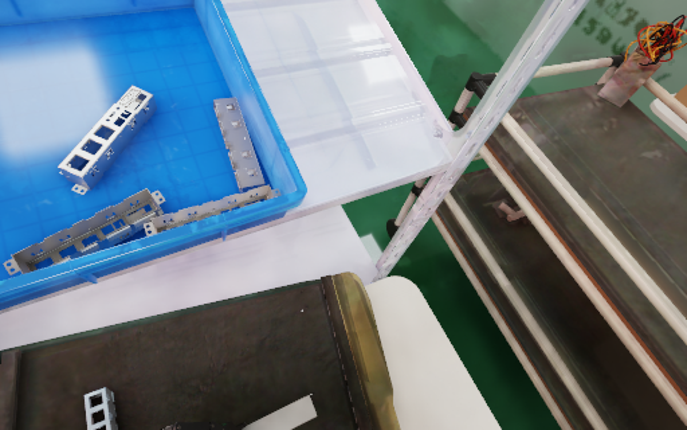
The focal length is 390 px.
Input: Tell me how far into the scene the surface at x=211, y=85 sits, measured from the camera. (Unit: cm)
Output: 49.8
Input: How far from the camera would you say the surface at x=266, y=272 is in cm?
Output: 82.2
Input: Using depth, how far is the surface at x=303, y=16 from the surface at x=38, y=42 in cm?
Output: 34.7
